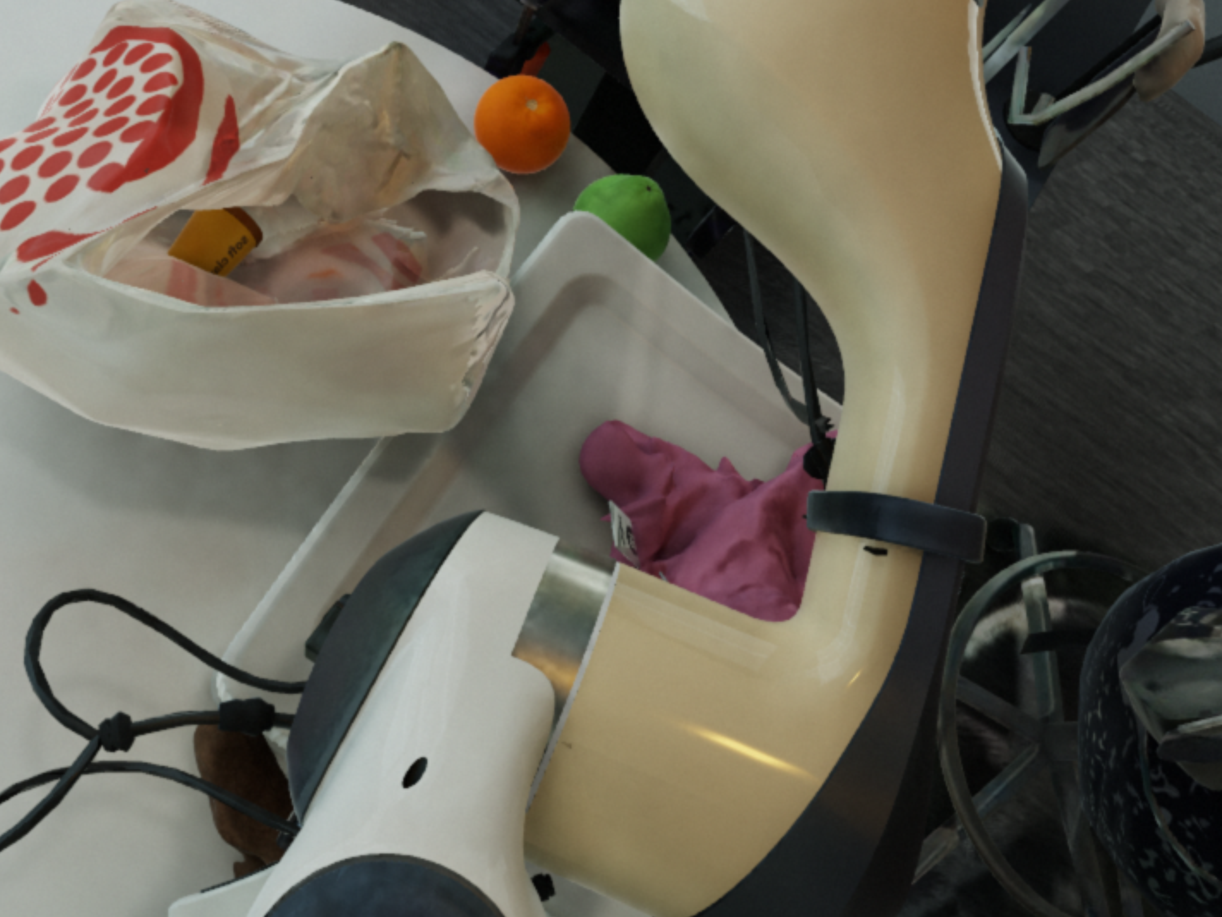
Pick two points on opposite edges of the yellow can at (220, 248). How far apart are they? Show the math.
Actual span ≈ 4.2 cm
Endpoints: (185, 225), (240, 261)
Span in pixels = √((240 - 185)² + (261 - 225)²) = 66 px
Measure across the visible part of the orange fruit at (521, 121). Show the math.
Actual span ≈ 7.2 cm
Endpoints: (521, 75), (521, 173)
Span in pixels = 173 - 75 = 98 px
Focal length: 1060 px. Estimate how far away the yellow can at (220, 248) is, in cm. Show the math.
Depth = focal length × actual span / span in pixels = 1060 × 4.2 / 66 = 67.5 cm
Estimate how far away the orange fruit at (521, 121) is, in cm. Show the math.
Depth = focal length × actual span / span in pixels = 1060 × 7.2 / 98 = 77.9 cm
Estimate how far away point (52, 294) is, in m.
0.459
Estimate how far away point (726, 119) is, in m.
0.305
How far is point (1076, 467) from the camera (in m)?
1.874
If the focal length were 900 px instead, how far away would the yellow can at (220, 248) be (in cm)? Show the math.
Depth = focal length × actual span / span in pixels = 900 × 4.2 / 66 = 57.3 cm
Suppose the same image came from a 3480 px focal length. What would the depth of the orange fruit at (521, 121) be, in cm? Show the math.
Depth = focal length × actual span / span in pixels = 3480 × 7.2 / 98 = 255.7 cm
